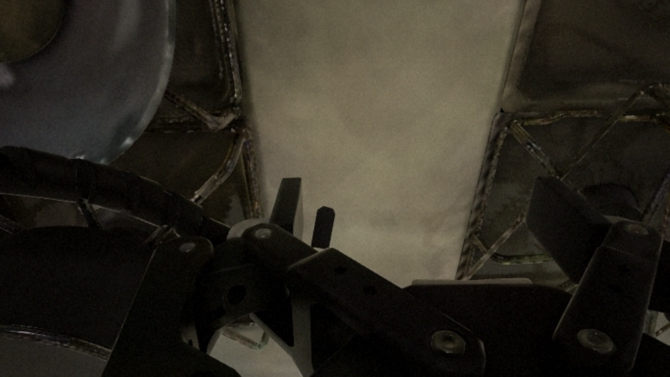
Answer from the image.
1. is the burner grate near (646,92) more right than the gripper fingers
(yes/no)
yes
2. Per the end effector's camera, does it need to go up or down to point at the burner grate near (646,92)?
It's up.
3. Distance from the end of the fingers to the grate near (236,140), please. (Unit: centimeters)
My estimate: 14.2 centimetres.
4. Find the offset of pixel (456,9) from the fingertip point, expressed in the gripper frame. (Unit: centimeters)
It needs 4.2 centimetres to the right, 6.2 centimetres up and 11.0 centimetres forward.
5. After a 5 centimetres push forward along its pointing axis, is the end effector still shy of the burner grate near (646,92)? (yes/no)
yes
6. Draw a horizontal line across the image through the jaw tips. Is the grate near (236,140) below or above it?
In the image, the grate near (236,140) is above the jaw tips.
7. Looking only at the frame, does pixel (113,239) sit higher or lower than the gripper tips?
In the frame, pixel (113,239) appears lower than the gripper tips.
